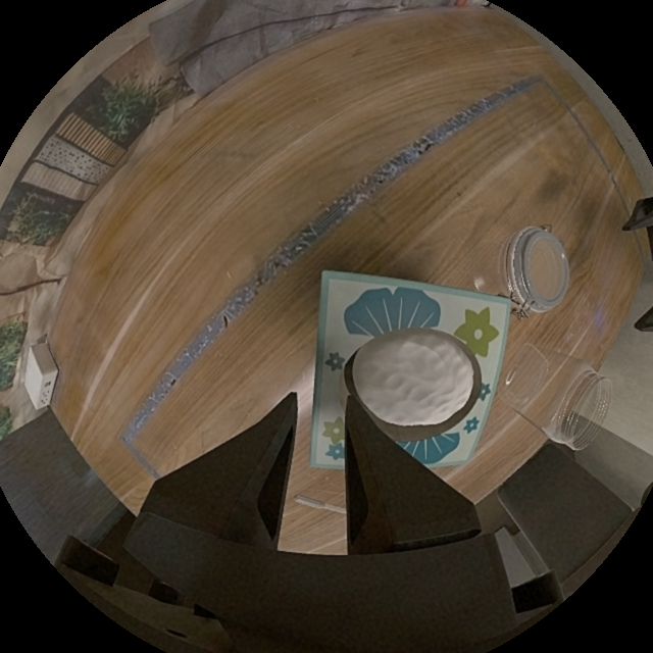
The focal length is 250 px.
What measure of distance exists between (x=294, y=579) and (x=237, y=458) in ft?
0.107

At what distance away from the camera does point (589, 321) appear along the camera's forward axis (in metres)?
0.245

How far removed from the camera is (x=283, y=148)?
22.8 cm

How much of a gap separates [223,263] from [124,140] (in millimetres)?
225

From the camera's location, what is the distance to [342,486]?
0.284 m

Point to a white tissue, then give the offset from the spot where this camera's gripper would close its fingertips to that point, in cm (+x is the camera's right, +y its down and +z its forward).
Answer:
[394,373], offset (3.6, -1.2, 1.0)

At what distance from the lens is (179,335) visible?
0.853ft

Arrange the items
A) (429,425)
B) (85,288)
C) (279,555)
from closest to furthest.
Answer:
1. (279,555)
2. (429,425)
3. (85,288)

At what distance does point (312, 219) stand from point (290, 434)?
210 millimetres

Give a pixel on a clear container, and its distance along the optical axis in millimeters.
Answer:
(535, 279), 157 millimeters

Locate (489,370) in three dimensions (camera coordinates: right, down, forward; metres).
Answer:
(0.093, 0.025, 0.121)

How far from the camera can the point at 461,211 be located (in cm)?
23.4

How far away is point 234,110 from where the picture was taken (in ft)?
0.719

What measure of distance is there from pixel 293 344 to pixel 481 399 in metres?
0.185

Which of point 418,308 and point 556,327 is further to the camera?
point 556,327

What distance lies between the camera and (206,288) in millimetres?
252

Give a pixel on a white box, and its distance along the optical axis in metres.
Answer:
(45, 359), 0.251 metres

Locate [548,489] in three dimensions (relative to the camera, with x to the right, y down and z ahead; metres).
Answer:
(0.417, 0.306, 0.264)

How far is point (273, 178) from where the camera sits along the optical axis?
0.234m

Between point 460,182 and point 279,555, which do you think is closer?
point 279,555
